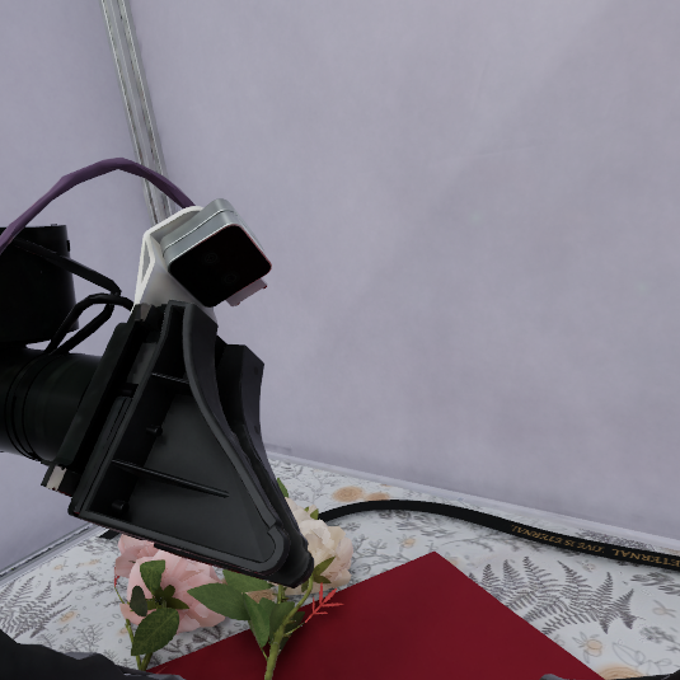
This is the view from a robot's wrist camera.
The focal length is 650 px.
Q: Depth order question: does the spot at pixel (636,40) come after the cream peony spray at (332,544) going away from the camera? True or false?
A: false
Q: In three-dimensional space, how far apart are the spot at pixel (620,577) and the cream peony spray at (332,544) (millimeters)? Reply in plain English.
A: In the real scene, the spot at pixel (620,577) and the cream peony spray at (332,544) are separated by 255 millimeters, point to point.
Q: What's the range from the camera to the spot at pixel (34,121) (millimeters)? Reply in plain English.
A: Judging by eye, the spot at pixel (34,121) is 824 millimeters from the camera.
